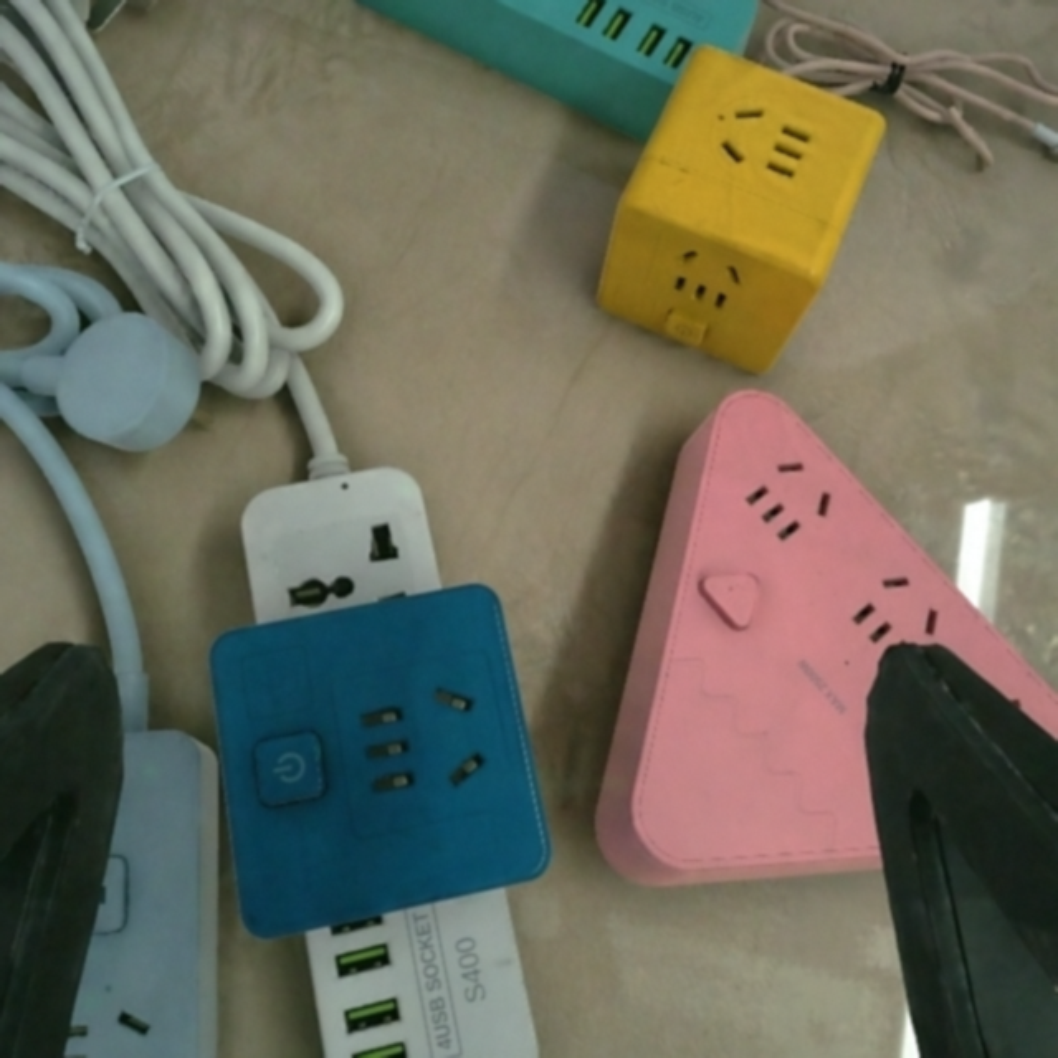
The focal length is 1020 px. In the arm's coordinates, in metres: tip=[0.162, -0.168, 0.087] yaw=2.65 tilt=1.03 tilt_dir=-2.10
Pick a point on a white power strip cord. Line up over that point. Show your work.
White power strip cord: at (311, 415)
Where the gripper would land: (483, 759)
Offset right in the picture ≈ -0.052 m
Offset up in the picture ≈ 0.105 m
Picture right, in the arm's axes = (cos(yaw), sin(yaw)) = (cos(2.65), sin(2.65)) = (-0.882, 0.472)
Picture up, in the arm's axes = (-sin(yaw), cos(yaw)) = (-0.472, -0.882)
Move = offset right × picture right + offset up × picture up = -0.052 × (-0.882, 0.472) + 0.105 × (-0.472, -0.882) = (-0.004, -0.117) m
New position = tip + move = (0.162, -0.168) + (-0.004, -0.117) = (0.158, -0.285) m
Distance to move = √((-0.004)² + (-0.117)²) = 0.117 m
Lined up before moving (within 0.02 m)? 0.117 ≥ 0.02, so no
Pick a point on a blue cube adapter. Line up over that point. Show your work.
Blue cube adapter: at (341, 766)
Where the gripper would land: (483, 759)
Offset right in the picture ≈ -0.027 m
Offset up in the picture ≈ -0.002 m
Picture right, in the arm's axes = (cos(yaw), sin(yaw)) = (cos(2.65), sin(2.65)) = (-0.882, 0.472)
Picture up, in the arm's axes = (-sin(yaw), cos(yaw)) = (-0.472, -0.882)
Move = offset right × picture right + offset up × picture up = -0.027 × (-0.882, 0.472) + (-0.002) × (-0.472, -0.882) = (0.025, -0.011) m
New position = tip + move = (0.162, -0.168) + (0.025, -0.011) = (0.187, -0.179) m
Distance to move = √(0.025² + (-0.011)²) = 0.027 m
Lined up before moving (within 0.02 m)? 0.027 ≥ 0.02, so no
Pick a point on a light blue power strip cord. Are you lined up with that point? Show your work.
Light blue power strip cord: at (37, 445)
Where the gripper would land: (483, 759)
Offset right in the picture ≈ -0.125 m
Offset up in the picture ≈ 0.090 m
Picture right, in the arm's axes = (cos(yaw), sin(yaw)) = (cos(2.65), sin(2.65)) = (-0.882, 0.472)
Picture up, in the arm's axes = (-sin(yaw), cos(yaw)) = (-0.472, -0.882)
Move = offset right × picture right + offset up × picture up = -0.125 × (-0.882, 0.472) + 0.090 × (-0.472, -0.882) = (0.068, -0.138) m
New position = tip + move = (0.162, -0.168) + (0.068, -0.138) = (0.230, -0.306) m
Distance to move = √(0.068² + (-0.138)²) = 0.154 m
Lined up (within 0.02 m)? 0.154 ≥ 0.02, so no
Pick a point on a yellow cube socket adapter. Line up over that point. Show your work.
Yellow cube socket adapter: at (764, 171)
Where the gripper would land: (483, 759)
Offset right in the picture ≈ 0.076 m
Offset up in the picture ≈ 0.160 m
Picture right, in the arm's axes = (cos(yaw), sin(yaw)) = (cos(2.65), sin(2.65)) = (-0.882, 0.472)
Picture up, in the arm's axes = (-sin(yaw), cos(yaw)) = (-0.472, -0.882)
Move = offset right × picture right + offset up × picture up = 0.076 × (-0.882, 0.472) + 0.160 × (-0.472, -0.882) = (-0.143, -0.105) m
New position = tip + move = (0.162, -0.168) + (-0.143, -0.105) = (0.019, -0.273) m
Distance to move = √((-0.143)² + (-0.105)²) = 0.177 m
Lined up before moving (within 0.02 m)? 0.177 ≥ 0.02, so no
